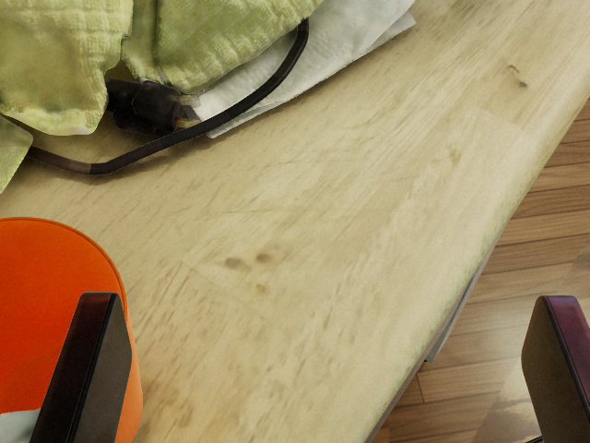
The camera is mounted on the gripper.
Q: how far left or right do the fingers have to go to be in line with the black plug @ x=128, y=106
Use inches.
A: 3.5 in to the left
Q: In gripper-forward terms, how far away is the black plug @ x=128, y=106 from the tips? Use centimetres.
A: 18.7 cm
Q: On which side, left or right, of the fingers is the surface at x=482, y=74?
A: right
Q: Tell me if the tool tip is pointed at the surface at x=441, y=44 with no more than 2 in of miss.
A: no
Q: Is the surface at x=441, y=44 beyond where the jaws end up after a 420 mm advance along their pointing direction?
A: no
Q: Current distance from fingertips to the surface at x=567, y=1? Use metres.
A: 0.332 m
